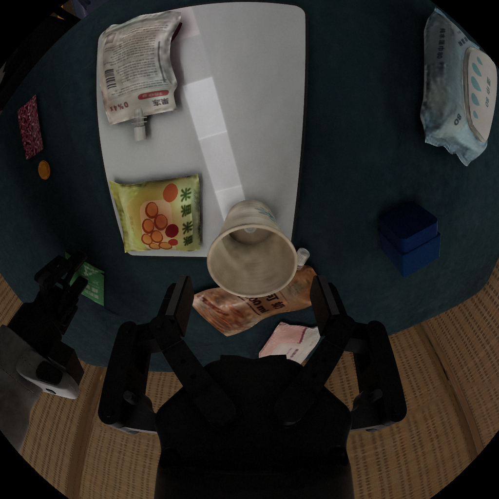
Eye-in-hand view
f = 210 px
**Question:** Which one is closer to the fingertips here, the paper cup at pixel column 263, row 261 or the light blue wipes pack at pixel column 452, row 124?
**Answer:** The paper cup.

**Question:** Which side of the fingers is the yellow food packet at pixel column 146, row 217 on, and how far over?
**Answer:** Left 0.110 m.

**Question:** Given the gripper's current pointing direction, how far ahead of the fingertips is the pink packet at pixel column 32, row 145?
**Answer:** 0.107 m.

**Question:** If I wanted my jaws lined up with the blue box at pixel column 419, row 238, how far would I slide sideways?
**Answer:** Right 0.187 m.

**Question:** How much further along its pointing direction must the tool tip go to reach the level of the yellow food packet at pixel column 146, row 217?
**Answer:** 0.075 m.

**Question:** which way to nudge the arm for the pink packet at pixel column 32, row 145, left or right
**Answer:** Left.

